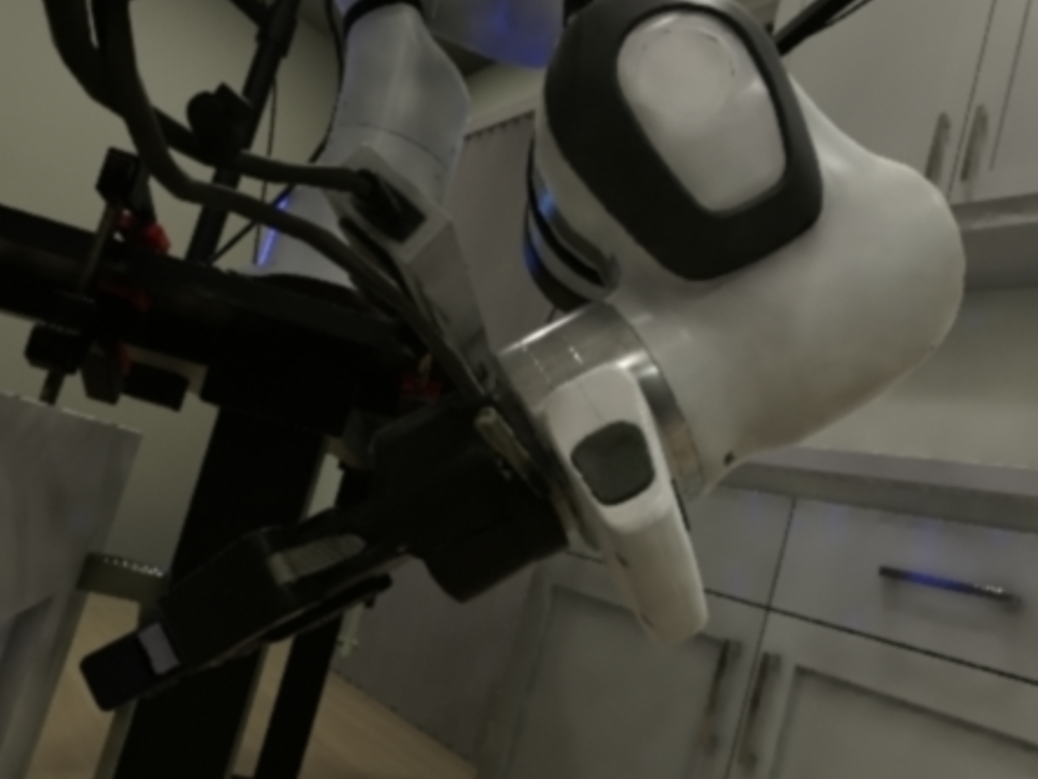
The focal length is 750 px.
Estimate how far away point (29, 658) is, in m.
0.242
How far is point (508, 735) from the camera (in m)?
1.358
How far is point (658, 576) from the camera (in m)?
0.223
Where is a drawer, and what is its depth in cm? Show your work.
Pixel: (964, 609)
Edge pixels: (963, 661), (997, 528)
Apparent span = √((997 − 963)² + (661 − 528)²) = 137 px
Real span ≈ 16.2 cm
Distance from the camera = focal length × real span ÷ apparent span = 750 × 16.2 ÷ 137 = 88.7 cm
